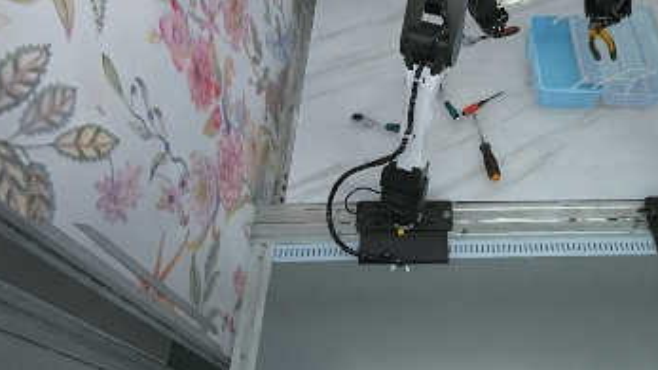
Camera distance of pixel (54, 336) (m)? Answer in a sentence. Looking through the camera, pixel (54, 336) is about 0.760 m away.
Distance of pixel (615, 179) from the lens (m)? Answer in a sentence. The image puts pixel (615, 179) at a depth of 0.983 m.
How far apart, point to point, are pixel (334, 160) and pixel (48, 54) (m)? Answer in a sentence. The straight-line distance between pixel (334, 160) and pixel (48, 54) is 0.665 m.
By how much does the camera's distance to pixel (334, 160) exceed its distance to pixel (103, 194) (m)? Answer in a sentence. The distance from the camera to pixel (334, 160) exceeds that to pixel (103, 194) by 0.510 m.
